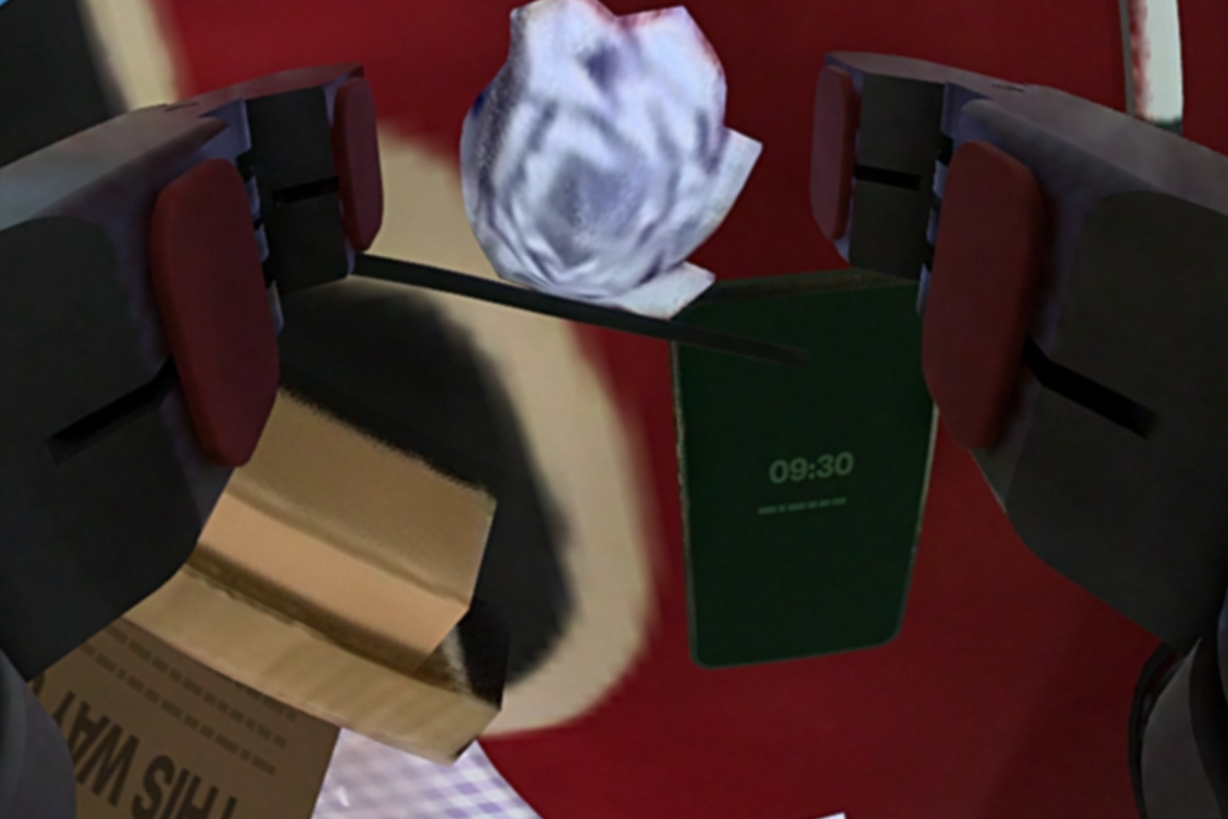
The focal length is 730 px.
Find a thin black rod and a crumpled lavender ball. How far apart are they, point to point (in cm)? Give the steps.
Thin black rod: at (423, 276), depth ≈ 14.6 cm
Crumpled lavender ball: at (555, 148), depth ≈ 15.2 cm
Difference across the image ≈ 3.8 cm
Depth difference = 15.2 − 14.6 = 0.6 cm
Distance = √(difference across the image² + depth difference²) = √(3.8² + 0.6²) = 3.8 cm
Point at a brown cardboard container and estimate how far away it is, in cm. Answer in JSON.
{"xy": [439, 728], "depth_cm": 20.5}
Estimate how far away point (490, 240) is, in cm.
17.2
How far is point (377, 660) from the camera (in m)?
0.193
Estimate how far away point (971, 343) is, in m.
0.077
